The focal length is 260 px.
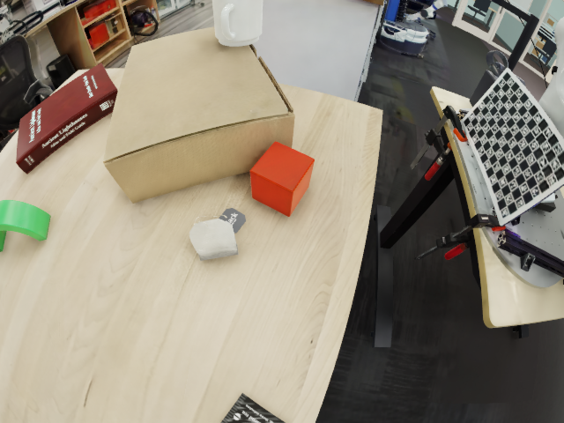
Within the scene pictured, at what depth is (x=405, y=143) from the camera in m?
1.613

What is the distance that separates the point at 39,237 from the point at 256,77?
377 millimetres

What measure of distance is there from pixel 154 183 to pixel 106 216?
3.49 inches

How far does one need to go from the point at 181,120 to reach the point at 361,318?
3.559ft

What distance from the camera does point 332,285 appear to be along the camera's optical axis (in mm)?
257

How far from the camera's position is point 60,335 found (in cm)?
20.3

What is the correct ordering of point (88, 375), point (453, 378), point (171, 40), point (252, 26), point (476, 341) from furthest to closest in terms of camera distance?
point (476, 341)
point (453, 378)
point (171, 40)
point (252, 26)
point (88, 375)

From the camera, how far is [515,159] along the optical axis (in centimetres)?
35.0

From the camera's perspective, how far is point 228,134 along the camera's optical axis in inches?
10.26

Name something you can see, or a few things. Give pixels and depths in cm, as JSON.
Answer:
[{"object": "white tea bag", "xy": [211, 239], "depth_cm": 23.8}, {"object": "dark red book", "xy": [64, 113], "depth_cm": 34.5}, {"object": "red cube block", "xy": [290, 178], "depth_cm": 25.6}, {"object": "brown cardboard box", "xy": [157, 134], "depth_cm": 24.1}, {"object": "checkerboard calibration board", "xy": [512, 179], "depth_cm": 35.6}]

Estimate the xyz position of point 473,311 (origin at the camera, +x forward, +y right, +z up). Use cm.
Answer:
(104.3, 101.7, -53.1)

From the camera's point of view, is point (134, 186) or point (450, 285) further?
point (450, 285)

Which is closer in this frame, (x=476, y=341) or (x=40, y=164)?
(x=40, y=164)

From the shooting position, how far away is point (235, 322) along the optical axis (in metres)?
0.235

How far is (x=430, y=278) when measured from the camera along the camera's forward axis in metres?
1.141

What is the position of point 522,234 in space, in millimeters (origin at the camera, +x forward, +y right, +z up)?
(388, 518, -50)

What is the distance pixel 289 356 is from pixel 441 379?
1196mm

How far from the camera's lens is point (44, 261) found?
0.808 ft
